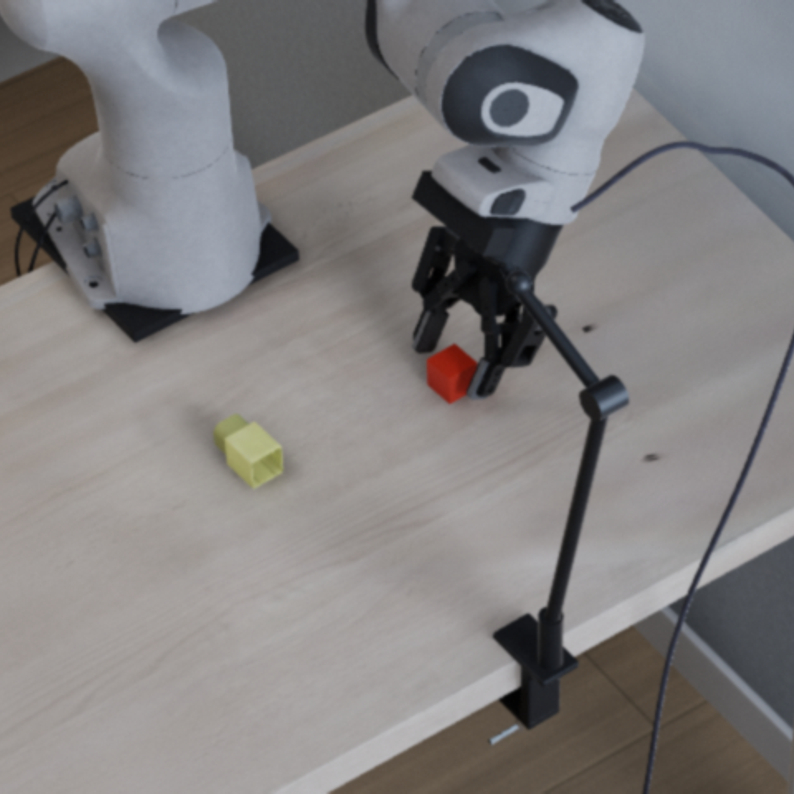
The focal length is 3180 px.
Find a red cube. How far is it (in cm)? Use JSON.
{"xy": [450, 379], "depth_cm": 261.2}
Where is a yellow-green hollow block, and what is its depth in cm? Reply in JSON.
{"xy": [262, 449], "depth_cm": 256.3}
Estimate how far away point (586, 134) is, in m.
2.49
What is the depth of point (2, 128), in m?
4.06
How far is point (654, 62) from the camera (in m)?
2.89
